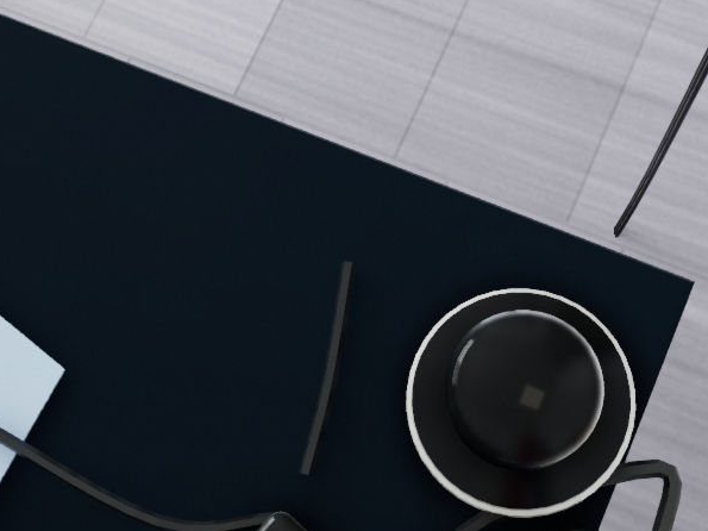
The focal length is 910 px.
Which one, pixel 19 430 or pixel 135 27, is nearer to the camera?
pixel 19 430

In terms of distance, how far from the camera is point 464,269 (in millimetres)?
218

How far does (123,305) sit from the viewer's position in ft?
0.746

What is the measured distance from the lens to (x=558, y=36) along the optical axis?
3.319 ft

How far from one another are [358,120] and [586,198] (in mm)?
263

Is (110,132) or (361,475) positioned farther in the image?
(110,132)

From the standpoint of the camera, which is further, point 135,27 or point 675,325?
point 135,27

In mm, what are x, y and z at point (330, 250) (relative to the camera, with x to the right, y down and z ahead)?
(-6, -4, 224)

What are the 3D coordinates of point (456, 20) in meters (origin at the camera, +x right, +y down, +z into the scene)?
(0.116, -0.275, 1.033)

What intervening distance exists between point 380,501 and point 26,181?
0.400 ft

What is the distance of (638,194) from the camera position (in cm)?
88.3

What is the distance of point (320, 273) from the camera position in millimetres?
223

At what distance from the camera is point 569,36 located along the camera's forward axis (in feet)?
3.313

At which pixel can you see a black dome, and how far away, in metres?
[507,362], 0.179 metres

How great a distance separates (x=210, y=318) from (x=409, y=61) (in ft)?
2.775

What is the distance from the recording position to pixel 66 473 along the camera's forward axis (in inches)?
8.36

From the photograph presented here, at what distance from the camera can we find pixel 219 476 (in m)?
0.213

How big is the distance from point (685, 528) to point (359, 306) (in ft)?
2.486
